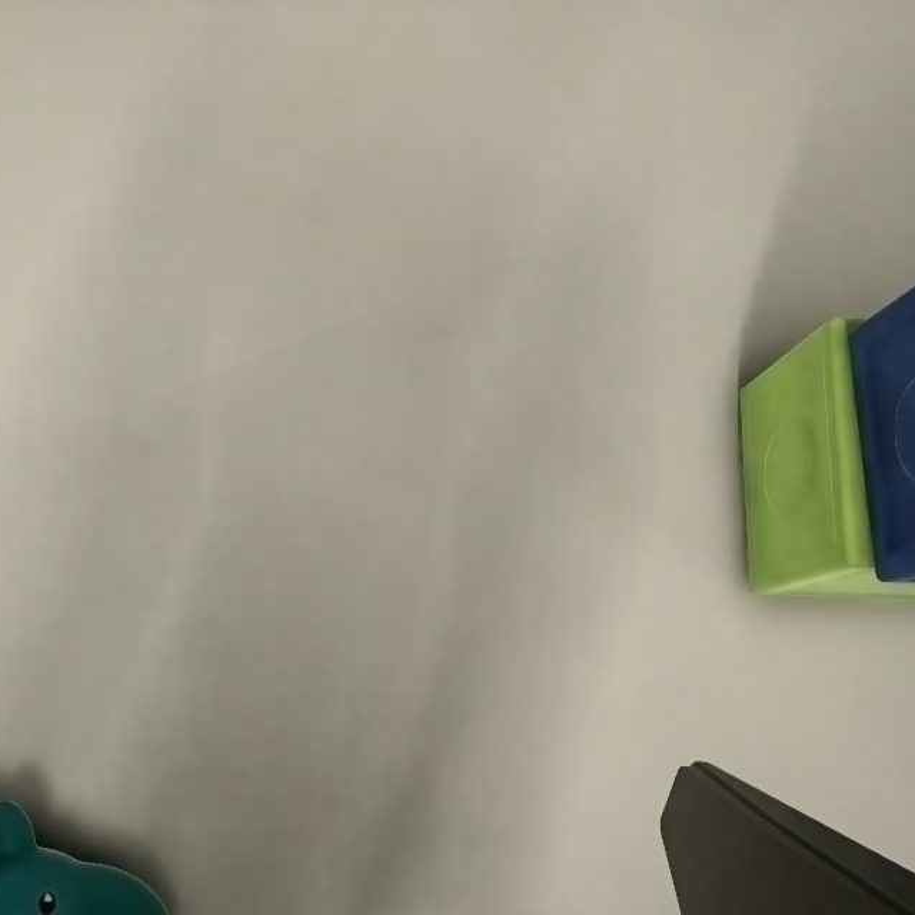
The forward distance from the fingertips along the gripper's pointing direction to the light green block seen at <784, 498> is 0.123 metres.
Centering the tool tip on the light green block seen at <784, 498> calls for a sideways translation of 0.107 metres to the right.
To reach the spot at <748, 339>, the hand has to go right.
The camera is separated from the spot at <608, 898> by 0.255 metres.
